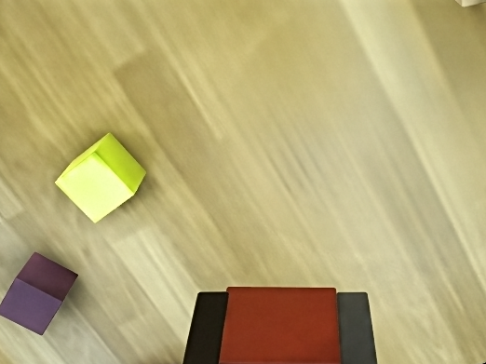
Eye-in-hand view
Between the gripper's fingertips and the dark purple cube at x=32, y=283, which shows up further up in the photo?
The dark purple cube at x=32, y=283
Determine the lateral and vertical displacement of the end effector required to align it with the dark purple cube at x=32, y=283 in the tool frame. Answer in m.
Left 0.126 m; down 0.091 m
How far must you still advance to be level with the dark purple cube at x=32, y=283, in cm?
14.8 cm
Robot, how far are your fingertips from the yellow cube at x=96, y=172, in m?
0.173 m
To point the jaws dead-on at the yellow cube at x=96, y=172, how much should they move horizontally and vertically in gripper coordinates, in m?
Left 0.086 m; down 0.030 m
